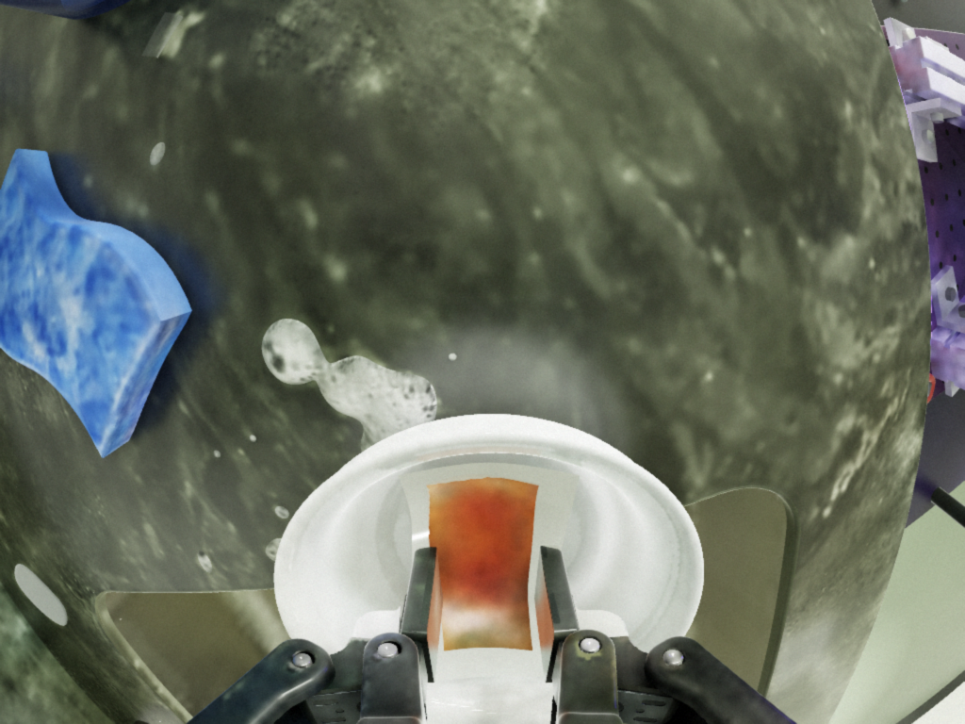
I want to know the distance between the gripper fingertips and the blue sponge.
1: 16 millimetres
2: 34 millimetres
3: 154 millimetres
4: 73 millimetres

3

